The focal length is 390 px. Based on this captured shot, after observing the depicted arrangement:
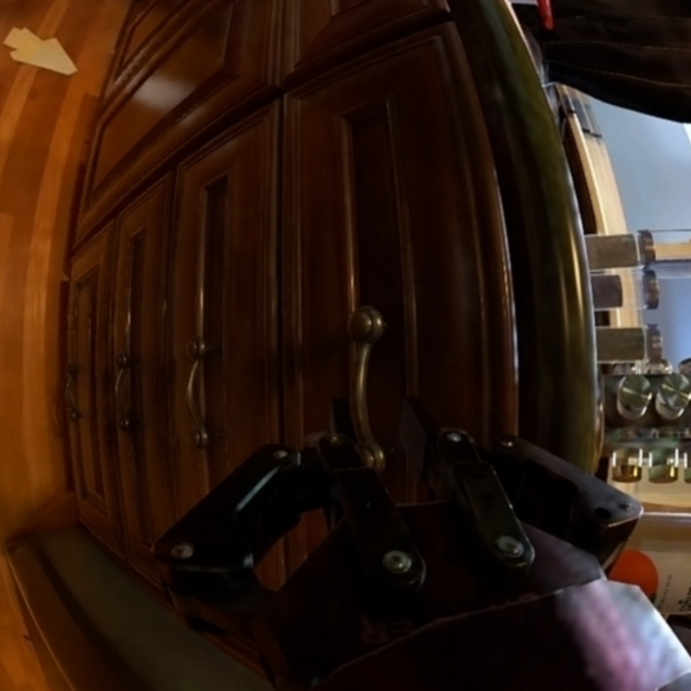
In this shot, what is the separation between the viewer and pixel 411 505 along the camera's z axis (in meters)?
0.095

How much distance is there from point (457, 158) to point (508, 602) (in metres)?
0.218

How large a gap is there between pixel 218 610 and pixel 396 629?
39 mm

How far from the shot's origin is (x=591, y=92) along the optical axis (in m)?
0.600

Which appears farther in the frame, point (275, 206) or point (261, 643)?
point (275, 206)

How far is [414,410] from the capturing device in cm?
15.3

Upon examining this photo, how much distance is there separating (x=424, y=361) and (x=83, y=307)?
58.2cm

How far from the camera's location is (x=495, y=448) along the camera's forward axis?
121 millimetres

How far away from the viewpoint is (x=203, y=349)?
30.5 centimetres

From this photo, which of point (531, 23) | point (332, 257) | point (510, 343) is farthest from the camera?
point (531, 23)

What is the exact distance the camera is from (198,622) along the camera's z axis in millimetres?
72

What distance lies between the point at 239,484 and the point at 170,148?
0.450 m

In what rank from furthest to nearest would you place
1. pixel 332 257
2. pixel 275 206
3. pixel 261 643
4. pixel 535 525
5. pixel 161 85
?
pixel 161 85 > pixel 275 206 > pixel 332 257 > pixel 535 525 > pixel 261 643

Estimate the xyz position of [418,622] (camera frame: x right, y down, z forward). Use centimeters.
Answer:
(1.5, 5.1, 5.9)

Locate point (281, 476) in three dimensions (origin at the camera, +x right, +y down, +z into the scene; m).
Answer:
(-0.019, 0.038, 0.108)

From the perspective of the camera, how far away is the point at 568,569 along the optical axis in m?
0.069

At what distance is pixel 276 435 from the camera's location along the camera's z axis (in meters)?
0.274

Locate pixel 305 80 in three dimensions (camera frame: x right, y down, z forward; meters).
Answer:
(-0.031, -0.238, 0.291)

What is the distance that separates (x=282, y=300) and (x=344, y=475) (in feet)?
0.647

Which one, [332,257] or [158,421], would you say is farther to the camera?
[158,421]

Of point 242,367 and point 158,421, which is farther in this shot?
point 158,421

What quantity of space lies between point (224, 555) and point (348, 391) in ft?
0.546

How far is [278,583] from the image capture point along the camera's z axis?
10.43 inches
